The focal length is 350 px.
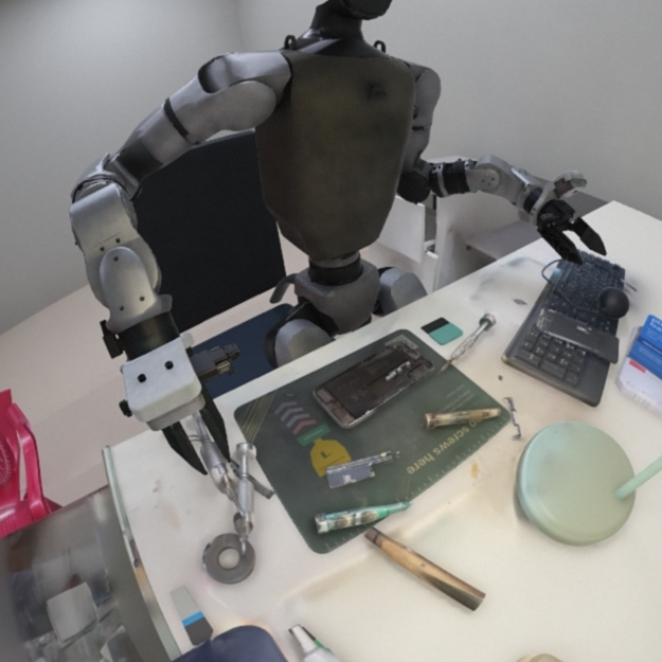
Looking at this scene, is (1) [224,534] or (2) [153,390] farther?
(1) [224,534]

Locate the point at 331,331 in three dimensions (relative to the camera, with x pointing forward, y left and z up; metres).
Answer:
(0.596, 0.000, 0.000)

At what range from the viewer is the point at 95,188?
0.788 feet

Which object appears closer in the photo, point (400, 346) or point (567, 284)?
point (400, 346)

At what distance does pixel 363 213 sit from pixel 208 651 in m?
0.522

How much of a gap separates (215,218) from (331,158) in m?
0.591

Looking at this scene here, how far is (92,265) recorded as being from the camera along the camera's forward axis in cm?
22.0

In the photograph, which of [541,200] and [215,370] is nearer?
[215,370]

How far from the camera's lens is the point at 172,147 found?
12.16 inches

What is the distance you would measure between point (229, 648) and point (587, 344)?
531mm

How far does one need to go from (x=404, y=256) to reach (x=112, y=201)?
1.228m

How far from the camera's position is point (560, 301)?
18.78 inches

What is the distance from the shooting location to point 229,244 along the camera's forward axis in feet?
3.033

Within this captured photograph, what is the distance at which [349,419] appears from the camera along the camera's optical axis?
0.370 m

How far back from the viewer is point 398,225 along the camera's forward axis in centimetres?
117.9

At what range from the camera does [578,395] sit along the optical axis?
1.136 feet

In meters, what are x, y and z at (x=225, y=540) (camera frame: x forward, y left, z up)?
(0.270, 0.096, -0.191)

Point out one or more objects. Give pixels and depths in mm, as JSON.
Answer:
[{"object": "silver screwdriver", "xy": [220, 472], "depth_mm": 265}, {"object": "brown screwdriver", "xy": [467, 416], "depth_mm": 347}, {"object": "green mat", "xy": [304, 441], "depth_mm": 360}]
